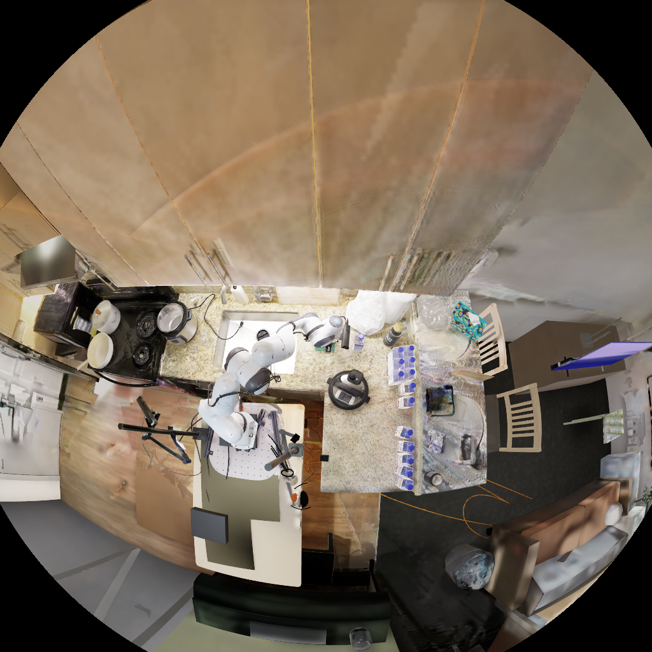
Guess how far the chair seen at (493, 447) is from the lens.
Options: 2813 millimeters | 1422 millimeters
1422 millimeters
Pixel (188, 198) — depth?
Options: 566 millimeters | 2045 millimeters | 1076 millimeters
566 millimeters
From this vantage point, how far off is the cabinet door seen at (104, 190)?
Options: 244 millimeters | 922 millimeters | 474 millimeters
474 millimeters
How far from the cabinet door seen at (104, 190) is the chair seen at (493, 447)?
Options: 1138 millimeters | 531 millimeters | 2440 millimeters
2440 millimeters
